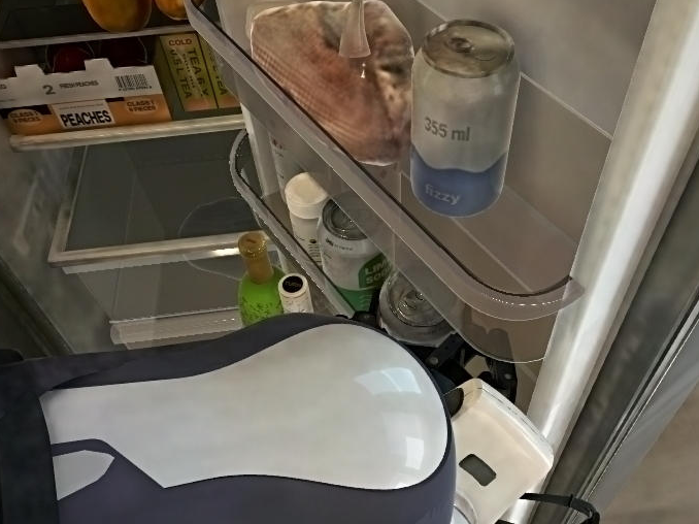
> Measured from the camera, is the spot at pixel x=457, y=505 farther than the grey blue container @ x=466, y=172? Answer yes or no.
no
> For this image, determine the depth of the spot at pixel x=223, y=510. Reply in plain English.
The spot at pixel x=223, y=510 sits 188 millimeters from the camera.
> Which of these is closer to the viewer: the spot at pixel x=340, y=117 or the spot at pixel x=18, y=177? Reply in plain English.
Between the spot at pixel x=340, y=117 and the spot at pixel x=18, y=177, the one closer to the camera is the spot at pixel x=340, y=117.
> What is the depth value of the spot at pixel x=597, y=284? Reply in plain English.
Looking through the camera, the spot at pixel x=597, y=284 is about 323 millimeters away.
> What's the range from the camera to the spot at pixel x=555, y=447? Reply in plain English.
From the lens, the spot at pixel x=555, y=447 is about 520 millimeters away.
> What depth would a depth sensor at the camera report for the spot at pixel x=602, y=502? Reply in plain English.
Relative to the camera, the spot at pixel x=602, y=502 sits at a depth of 687 millimeters.
> Please estimate how far the grey blue container @ x=466, y=172 lies from the spot at pixel x=18, y=177. Reply in plain English.
Going straight from the grey blue container @ x=466, y=172 to the spot at pixel x=18, y=177 covers 845 millimeters.
